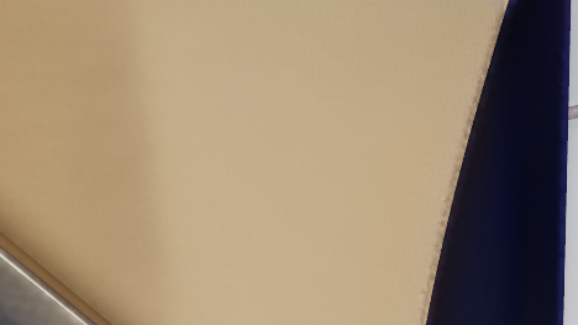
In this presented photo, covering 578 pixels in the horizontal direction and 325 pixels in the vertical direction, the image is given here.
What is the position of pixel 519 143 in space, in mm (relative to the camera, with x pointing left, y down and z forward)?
(-128, -10, 354)

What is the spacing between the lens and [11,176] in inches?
8.82

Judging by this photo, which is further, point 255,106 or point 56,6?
point 255,106

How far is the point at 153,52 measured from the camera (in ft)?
0.783

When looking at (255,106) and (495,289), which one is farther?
(495,289)

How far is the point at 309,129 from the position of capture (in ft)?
0.917

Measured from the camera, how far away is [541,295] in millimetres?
385

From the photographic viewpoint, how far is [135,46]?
235mm

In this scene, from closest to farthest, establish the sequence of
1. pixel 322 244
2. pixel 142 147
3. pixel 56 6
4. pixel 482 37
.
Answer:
1. pixel 56 6
2. pixel 142 147
3. pixel 322 244
4. pixel 482 37

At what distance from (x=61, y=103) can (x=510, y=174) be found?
9.48 inches

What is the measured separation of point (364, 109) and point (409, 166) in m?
0.041

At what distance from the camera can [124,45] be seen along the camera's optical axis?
23.3 centimetres

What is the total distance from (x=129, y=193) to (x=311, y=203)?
0.081 m

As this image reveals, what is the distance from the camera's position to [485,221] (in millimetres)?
357

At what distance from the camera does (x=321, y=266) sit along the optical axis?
0.979 ft

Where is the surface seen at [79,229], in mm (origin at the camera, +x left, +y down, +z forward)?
(73, 23, 239)

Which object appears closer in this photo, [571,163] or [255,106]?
[255,106]

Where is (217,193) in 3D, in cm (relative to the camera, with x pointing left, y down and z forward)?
(2.8, 1.2, 26.4)

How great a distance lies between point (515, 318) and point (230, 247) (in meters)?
0.203

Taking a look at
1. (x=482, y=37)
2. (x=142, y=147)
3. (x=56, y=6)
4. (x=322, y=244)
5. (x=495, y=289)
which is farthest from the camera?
(x=495, y=289)

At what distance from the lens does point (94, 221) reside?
0.241 metres

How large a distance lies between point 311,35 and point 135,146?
85 mm

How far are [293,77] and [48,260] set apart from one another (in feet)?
0.373
